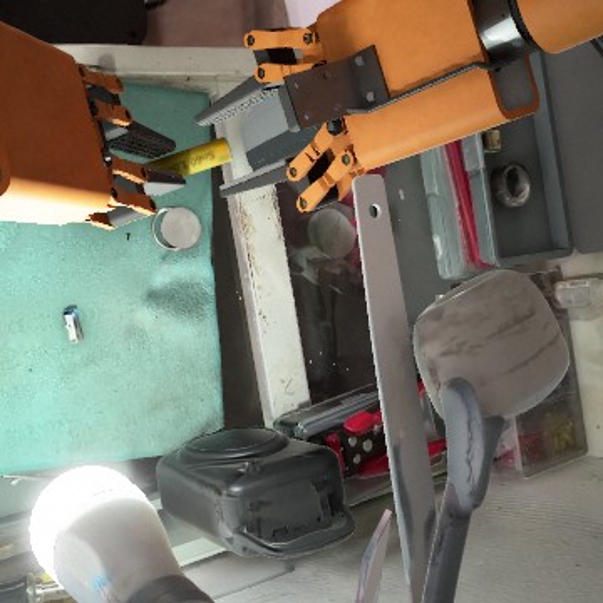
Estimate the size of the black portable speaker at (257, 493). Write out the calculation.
Real size ≈ 15.3 cm
Edges: (159, 493), (344, 493)
Apparent size = 344 - 159 = 185 px
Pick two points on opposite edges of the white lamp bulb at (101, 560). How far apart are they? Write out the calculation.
Real size ≈ 5.0 cm
Edges: (62, 586), (162, 522)
Apparent size = √((162 - 62)² + (586 - 522)²) = 119 px
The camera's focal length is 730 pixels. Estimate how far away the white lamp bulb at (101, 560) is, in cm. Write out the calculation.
Distance = focal length · real size / apparent size = 730 · 5.0 / 119 = 30.7 cm
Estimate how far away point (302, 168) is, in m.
0.415
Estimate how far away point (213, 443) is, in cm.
59.1
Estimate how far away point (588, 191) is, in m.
0.731
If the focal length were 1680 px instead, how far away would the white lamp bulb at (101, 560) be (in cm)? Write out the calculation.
Distance = focal length · real size / apparent size = 1680 · 5.0 / 119 = 70.6 cm
